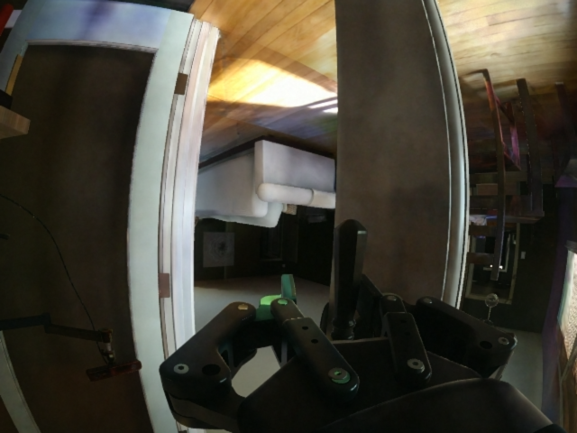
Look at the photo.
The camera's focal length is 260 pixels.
For the TCP to aim directly at pixel (340,146), the required in-plane correction is 3 centimetres to the right and 10 centimetres up.
Measured from the camera, pixel (421,217) is 17 centimetres away.
Before approaching pixel (421,217), the arm must first move 7 centimetres to the right and 4 centimetres up.
